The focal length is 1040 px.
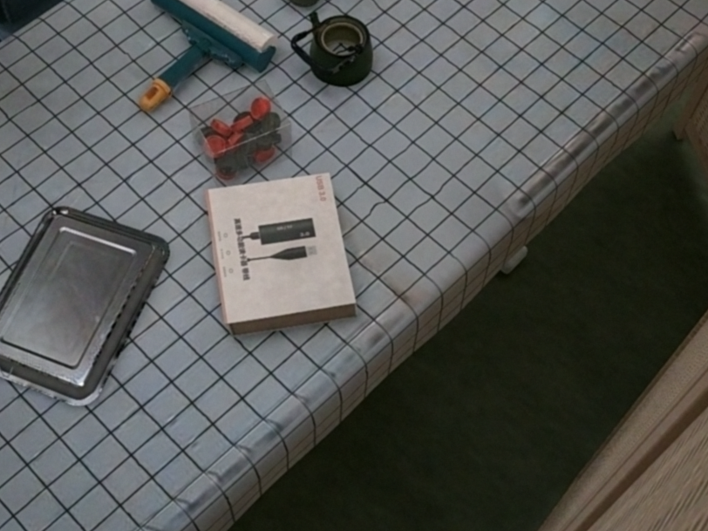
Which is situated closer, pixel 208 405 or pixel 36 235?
pixel 208 405

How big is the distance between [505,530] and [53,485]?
994 mm

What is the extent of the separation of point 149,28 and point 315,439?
0.656 m

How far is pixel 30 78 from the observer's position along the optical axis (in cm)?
147.7

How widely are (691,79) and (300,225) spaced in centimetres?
70.5

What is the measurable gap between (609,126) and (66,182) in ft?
2.484

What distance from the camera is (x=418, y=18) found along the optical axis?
156.0 cm

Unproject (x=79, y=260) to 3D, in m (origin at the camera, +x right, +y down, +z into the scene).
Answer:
(-0.351, -0.007, 1.328)

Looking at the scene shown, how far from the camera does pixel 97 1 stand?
1548mm

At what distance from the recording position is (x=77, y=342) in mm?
1274

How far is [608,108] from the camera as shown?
1.495m

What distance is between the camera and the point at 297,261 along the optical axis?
51.40 inches

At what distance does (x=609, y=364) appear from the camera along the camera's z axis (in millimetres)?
2106

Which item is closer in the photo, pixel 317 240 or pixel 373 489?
pixel 317 240

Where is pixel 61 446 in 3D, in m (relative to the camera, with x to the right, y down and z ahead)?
(-0.346, 0.215, 1.228)

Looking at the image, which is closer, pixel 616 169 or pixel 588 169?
pixel 588 169

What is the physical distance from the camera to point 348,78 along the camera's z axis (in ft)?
4.846
